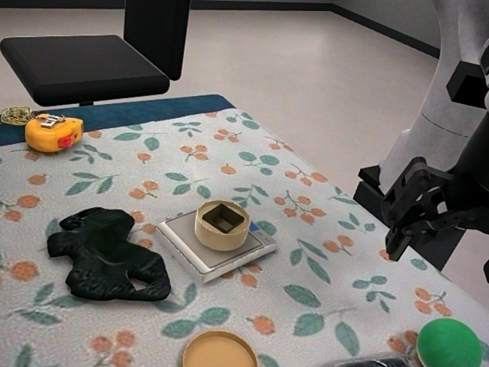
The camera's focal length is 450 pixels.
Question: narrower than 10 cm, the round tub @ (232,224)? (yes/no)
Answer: yes

